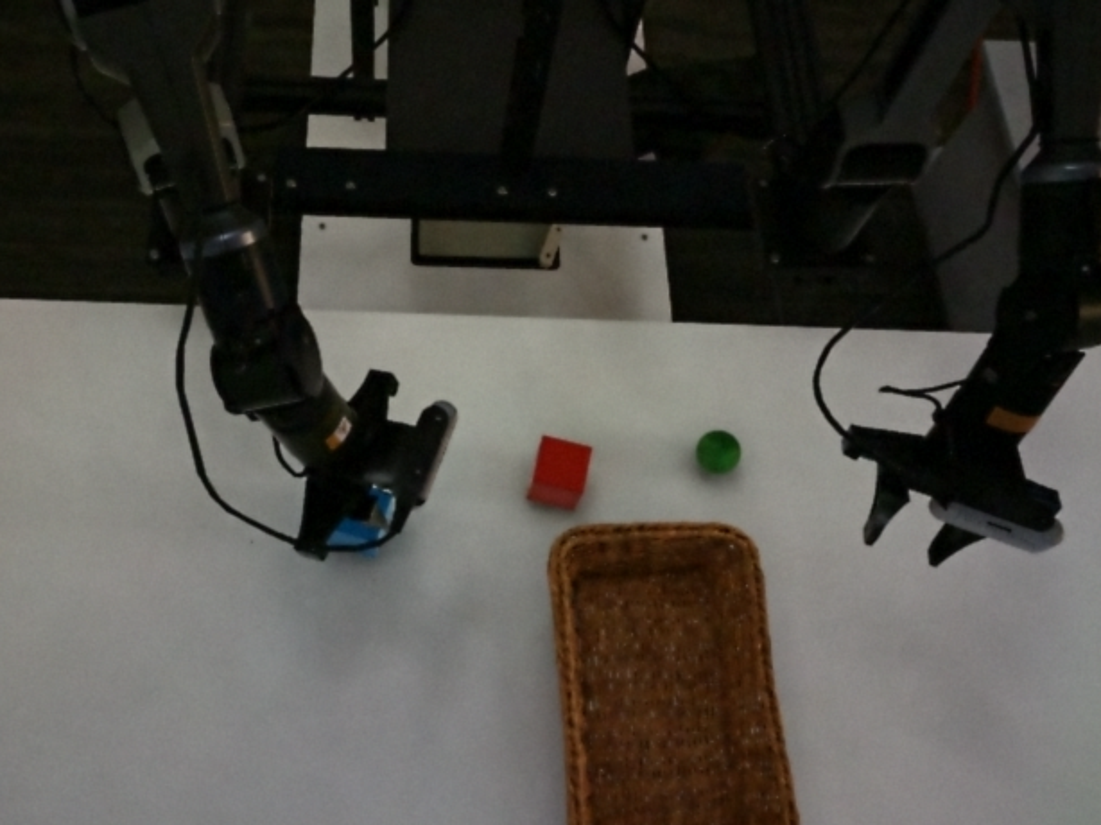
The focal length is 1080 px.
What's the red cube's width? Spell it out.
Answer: Five centimetres
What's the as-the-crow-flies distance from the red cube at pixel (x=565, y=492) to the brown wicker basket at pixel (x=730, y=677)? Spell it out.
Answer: Twenty-two centimetres
